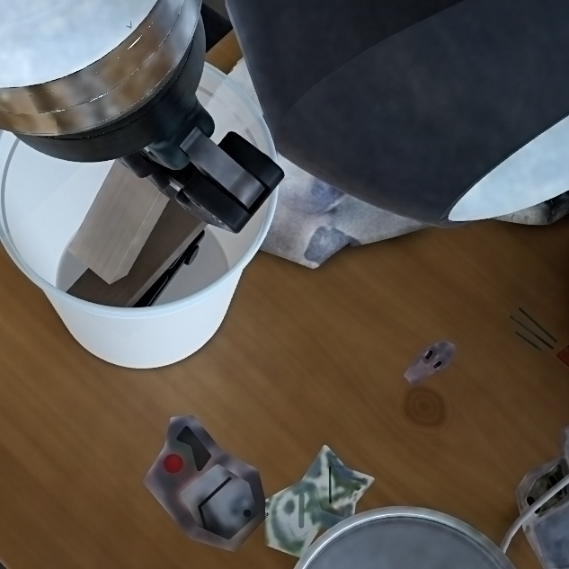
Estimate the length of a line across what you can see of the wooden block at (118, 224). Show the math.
Actual span: about 2.8 cm
Endpoints: (89, 208), (146, 240)
Apparent span = sqrt((146 - 89)^2 + (240 - 208)^2) = 65 px
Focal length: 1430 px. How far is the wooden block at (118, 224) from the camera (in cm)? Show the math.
Depth = focal length * actual span / apparent span = 1430 * 2.8 / 65 = 61.6 cm
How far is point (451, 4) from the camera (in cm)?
24.6
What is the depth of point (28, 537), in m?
0.652
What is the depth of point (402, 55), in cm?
25.3
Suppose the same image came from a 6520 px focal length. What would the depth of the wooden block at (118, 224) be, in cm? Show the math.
Depth = focal length * actual span / apparent span = 6520 * 2.8 / 65 = 280.9 cm
